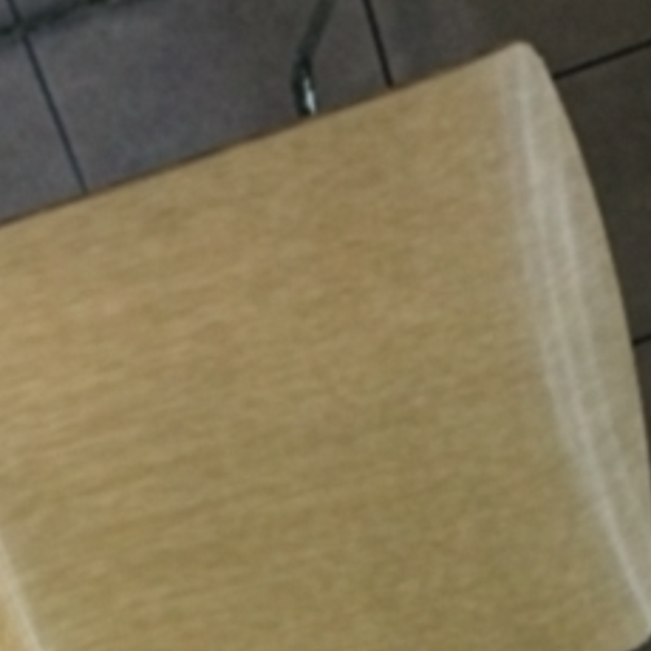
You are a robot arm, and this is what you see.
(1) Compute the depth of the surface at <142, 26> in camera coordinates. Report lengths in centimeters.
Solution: 96.8 cm
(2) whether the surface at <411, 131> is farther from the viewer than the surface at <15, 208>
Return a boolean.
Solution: false
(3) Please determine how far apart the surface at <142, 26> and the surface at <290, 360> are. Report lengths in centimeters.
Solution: 46.8 cm
